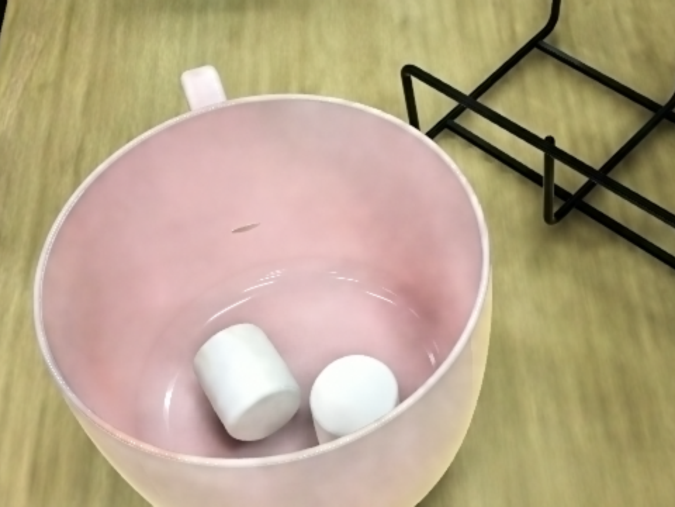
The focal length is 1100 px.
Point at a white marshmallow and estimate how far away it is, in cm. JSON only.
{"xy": [242, 383], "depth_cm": 34.5}
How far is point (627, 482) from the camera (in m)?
0.355
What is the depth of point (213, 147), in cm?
35.0
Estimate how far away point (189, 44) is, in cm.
48.6
